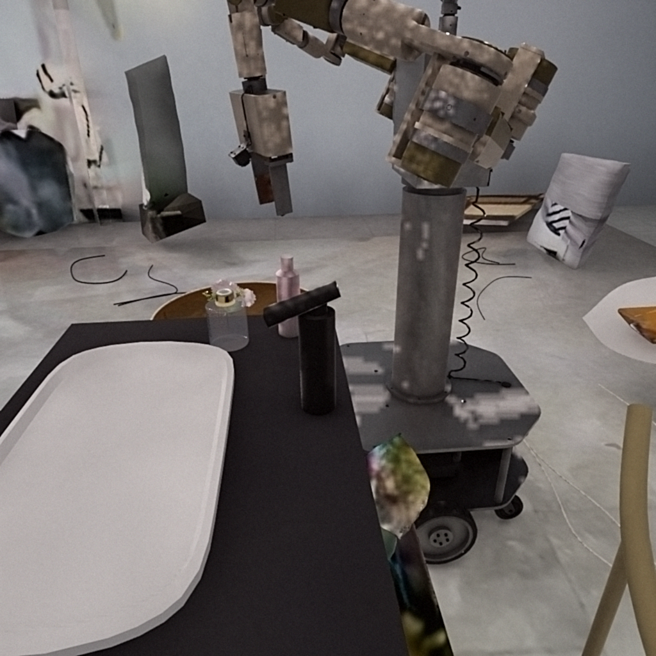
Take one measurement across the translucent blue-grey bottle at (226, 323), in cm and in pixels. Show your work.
Actual size ≈ 10.4 cm
Endpoints: (223, 288), (230, 351)
Size in pixels = √((230 − 223)² + (351 − 288)²) = 63 px
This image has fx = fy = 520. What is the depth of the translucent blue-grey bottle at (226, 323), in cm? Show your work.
Distance from the camera = focal length × actual size / size in pixels = 520 × 10.4 / 63 = 85.8 cm
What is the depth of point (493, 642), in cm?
121.1
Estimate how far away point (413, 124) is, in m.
0.593
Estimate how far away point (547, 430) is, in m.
1.920
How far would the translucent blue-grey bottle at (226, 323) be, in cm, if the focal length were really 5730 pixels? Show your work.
Distance from the camera = focal length × actual size / size in pixels = 5730 × 10.4 / 63 = 945.9 cm
